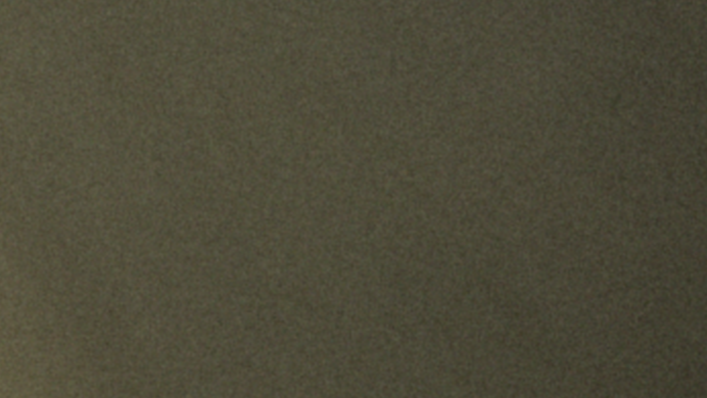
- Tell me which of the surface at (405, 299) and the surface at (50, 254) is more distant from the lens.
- the surface at (50, 254)
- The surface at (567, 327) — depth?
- 3.2 in
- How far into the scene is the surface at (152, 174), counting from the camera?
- 4.2 in
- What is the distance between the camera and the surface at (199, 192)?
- 4.1 in
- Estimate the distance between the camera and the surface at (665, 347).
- 3.0 in
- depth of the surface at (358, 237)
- 3.6 in
